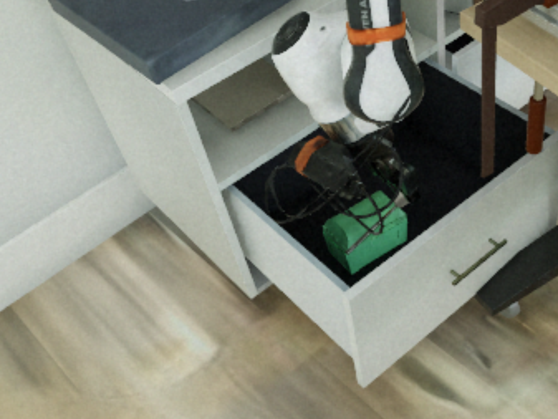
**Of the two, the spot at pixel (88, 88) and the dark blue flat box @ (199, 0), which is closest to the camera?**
dark blue flat box @ (199, 0)

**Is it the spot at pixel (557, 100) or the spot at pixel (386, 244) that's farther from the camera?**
spot at pixel (557, 100)

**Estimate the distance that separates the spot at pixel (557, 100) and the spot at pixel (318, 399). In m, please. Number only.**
1.00

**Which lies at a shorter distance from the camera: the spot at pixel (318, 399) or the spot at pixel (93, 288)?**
spot at pixel (318, 399)

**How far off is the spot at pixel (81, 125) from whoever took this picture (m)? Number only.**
1.56

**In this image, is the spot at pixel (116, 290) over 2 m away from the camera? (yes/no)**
No

